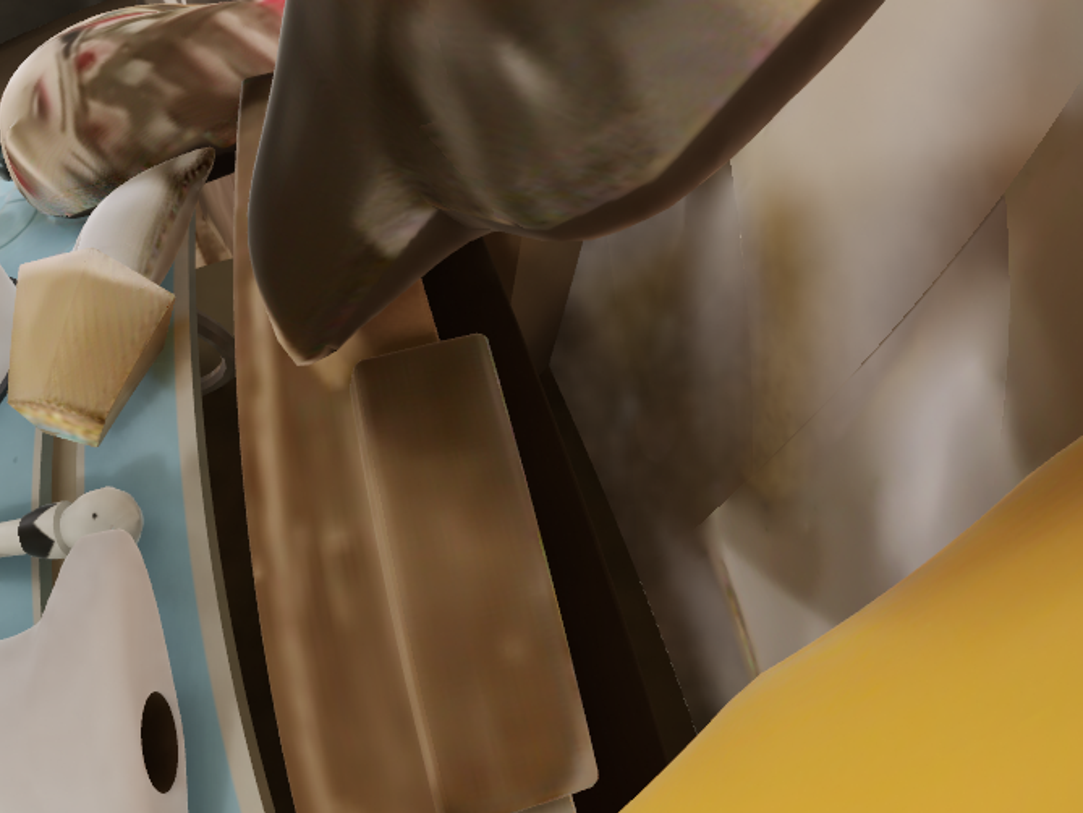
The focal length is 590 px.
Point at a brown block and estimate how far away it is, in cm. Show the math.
Location: (413, 417)
Opposite edges: (388, 598), (546, 561)
Size in the image = √((546 - 388)² + (598 - 561)²) = 162 px
Real size ≈ 2.3 cm
Distance from the camera = focal length × real size / size in the image = 590 × 2.3 / 162 = 8.4 cm
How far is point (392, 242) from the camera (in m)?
0.080
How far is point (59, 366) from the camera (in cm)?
12.4
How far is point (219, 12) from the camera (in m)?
0.150
